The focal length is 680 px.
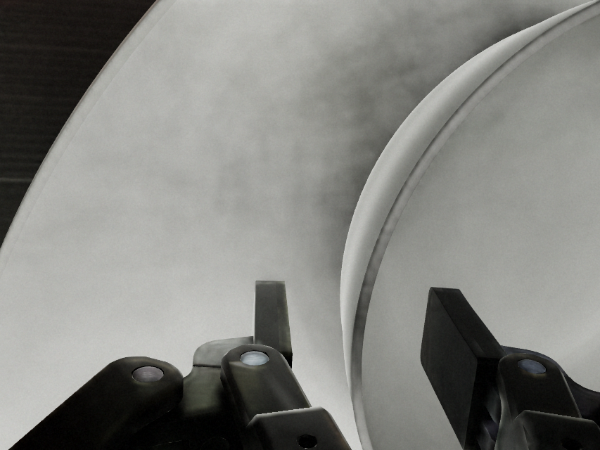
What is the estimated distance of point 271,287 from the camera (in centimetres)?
15.9

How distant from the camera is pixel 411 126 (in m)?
0.17

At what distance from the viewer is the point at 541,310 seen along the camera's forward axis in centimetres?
24.7

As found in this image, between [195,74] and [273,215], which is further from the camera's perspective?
[273,215]

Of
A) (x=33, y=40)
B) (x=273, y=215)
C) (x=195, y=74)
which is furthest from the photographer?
(x=33, y=40)

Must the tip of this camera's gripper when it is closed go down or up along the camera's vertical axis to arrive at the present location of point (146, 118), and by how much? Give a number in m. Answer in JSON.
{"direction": "up", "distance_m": 0.054}

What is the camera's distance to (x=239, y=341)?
14.0cm

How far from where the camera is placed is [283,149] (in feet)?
0.68

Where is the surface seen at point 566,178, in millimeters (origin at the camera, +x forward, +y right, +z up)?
(231, 91, 16)

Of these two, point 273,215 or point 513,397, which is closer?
point 513,397

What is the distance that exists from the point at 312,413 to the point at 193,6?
12.7 cm

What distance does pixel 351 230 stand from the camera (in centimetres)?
18.3

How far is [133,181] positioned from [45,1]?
0.74m

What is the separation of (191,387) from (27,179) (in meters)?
0.85

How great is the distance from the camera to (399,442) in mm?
208

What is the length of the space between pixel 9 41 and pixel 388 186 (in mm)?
809

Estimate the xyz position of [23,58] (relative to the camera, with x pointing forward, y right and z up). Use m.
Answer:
(0.846, -0.346, 0.209)

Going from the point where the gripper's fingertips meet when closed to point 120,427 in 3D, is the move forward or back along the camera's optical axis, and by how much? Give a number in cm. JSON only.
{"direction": "back", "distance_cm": 7.0}

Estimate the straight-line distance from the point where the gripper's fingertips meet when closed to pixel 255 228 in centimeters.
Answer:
5.4

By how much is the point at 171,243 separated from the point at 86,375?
0.166 ft

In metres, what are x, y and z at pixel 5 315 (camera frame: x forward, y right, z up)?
(0.200, -0.087, -0.027)

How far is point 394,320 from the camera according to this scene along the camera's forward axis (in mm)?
227

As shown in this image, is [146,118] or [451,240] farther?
[451,240]

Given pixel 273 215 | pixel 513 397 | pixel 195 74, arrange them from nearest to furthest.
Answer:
1. pixel 513 397
2. pixel 195 74
3. pixel 273 215

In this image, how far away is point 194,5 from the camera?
0.611ft

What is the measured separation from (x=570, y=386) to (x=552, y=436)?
37 millimetres

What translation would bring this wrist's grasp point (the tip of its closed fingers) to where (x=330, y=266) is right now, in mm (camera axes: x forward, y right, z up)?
(52, -3, 10)
